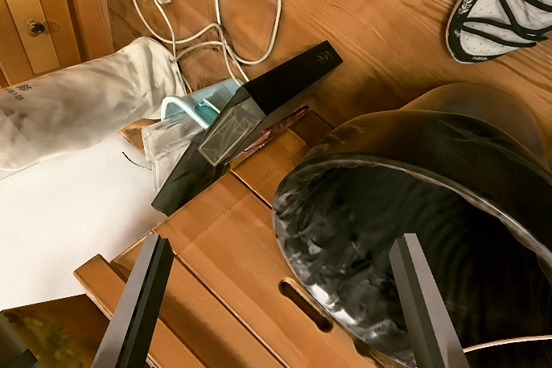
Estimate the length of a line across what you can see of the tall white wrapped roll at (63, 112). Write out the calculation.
True size ≈ 16.9 cm
Endpoints: (49, 73), (78, 151)
Size in the image = √((78 - 49)² + (151 - 73)²) = 83 px
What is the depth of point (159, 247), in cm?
10.9
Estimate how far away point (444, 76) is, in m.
0.452
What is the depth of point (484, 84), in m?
0.421
